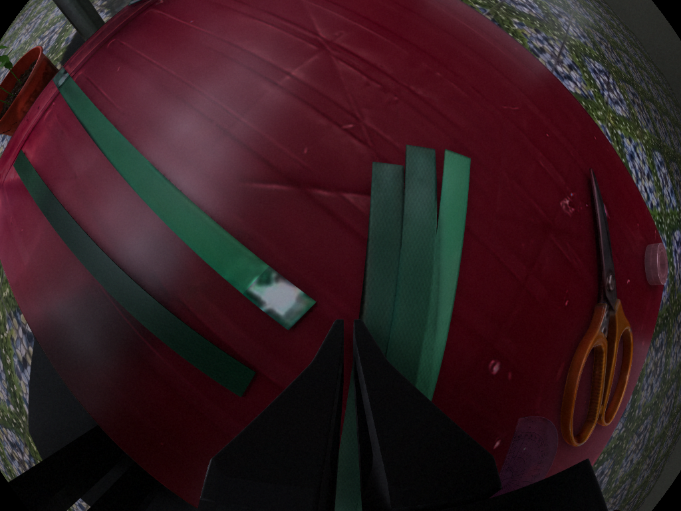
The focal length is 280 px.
Left or right of the claw is the tape roll located at (x=653, y=268)? Reply in plain English.
=> Right, no doubt.
Is point (x=425, y=190) on the left or right of the gripper as seen in the photo? Reply in plain English.
=> Right for point (x=425, y=190).
Work out how far left or right the green strip located at (x=382, y=251) is from the claw. [m] Reply in plain English.
=> It comes to 0.015 m to the right.
